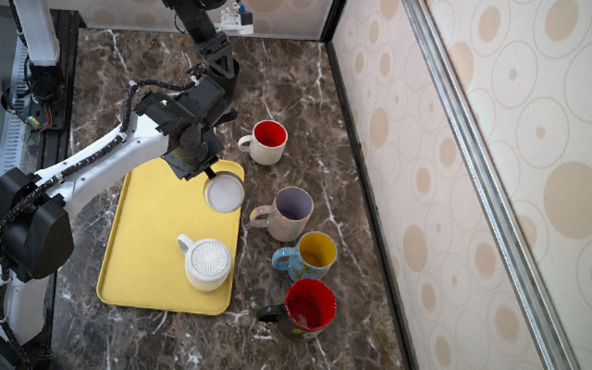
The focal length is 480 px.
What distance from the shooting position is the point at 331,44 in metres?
1.528

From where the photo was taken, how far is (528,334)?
74.6 centimetres

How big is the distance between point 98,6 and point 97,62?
0.613 ft

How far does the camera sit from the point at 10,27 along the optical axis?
4.126ft

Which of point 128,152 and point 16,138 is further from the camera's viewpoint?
point 16,138

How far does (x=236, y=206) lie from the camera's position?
915 millimetres

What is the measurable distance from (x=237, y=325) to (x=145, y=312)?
0.188 m

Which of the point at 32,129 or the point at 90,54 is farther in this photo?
the point at 90,54

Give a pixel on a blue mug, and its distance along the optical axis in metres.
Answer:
[314, 257], 1.114 metres

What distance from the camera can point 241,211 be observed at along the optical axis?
114.2cm

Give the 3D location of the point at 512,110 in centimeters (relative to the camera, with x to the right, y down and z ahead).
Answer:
(34.4, -11.8, 76.7)

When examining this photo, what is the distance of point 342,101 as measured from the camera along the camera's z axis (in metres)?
1.427

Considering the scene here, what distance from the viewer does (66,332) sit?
36.55 inches

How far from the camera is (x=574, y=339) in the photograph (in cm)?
66.0

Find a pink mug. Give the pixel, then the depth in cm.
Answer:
(289, 204), 113.4 cm

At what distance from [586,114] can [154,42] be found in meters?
1.097

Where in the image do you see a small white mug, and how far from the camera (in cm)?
(266, 141), 124.8 cm

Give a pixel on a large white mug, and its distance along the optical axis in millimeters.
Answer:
[214, 268], 963 millimeters

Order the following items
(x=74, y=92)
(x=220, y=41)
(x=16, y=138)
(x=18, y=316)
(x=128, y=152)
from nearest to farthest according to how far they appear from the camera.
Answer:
(x=128, y=152) < (x=18, y=316) < (x=220, y=41) < (x=16, y=138) < (x=74, y=92)

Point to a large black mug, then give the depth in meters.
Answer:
[299, 302], 1.053 meters

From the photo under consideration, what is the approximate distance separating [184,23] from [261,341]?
2.248ft

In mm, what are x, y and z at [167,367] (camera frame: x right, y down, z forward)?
(-249, 354, 937)
